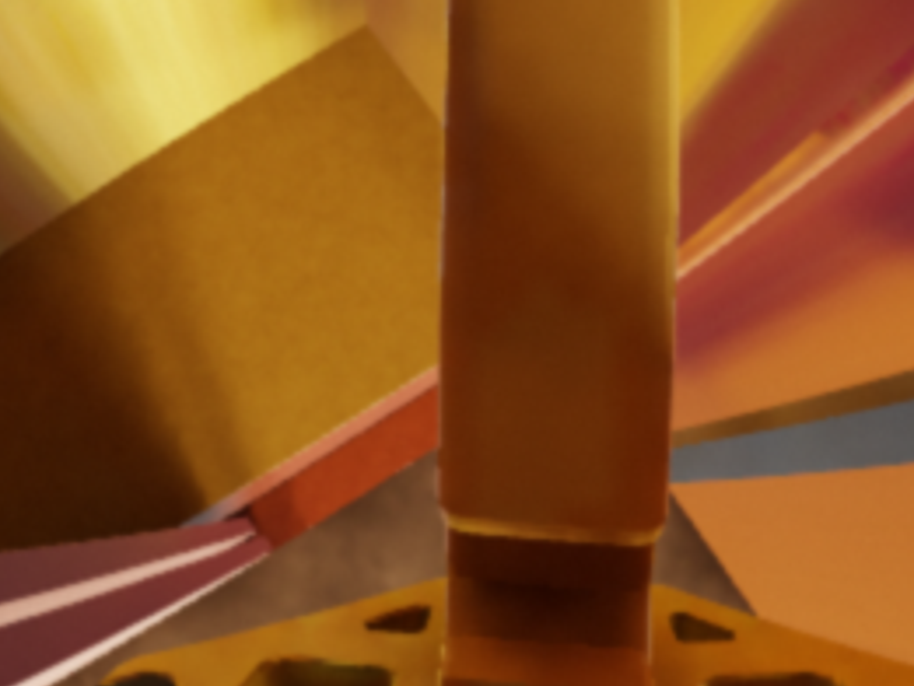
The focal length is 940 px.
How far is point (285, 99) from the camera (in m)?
1.29
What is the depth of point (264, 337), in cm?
119.2
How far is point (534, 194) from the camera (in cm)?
5.6
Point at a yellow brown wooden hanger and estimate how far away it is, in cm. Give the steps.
Position in the image: (548, 22)
Edges: (441, 140), (679, 145)
Size in pixels = √((679 − 441)² + (145 − 140)²) = 238 px
Physical size ≈ 1.4 cm
Distance from the camera = focal length × physical size ÷ size in pixels = 940 × 1.4 ÷ 238 = 5.5 cm
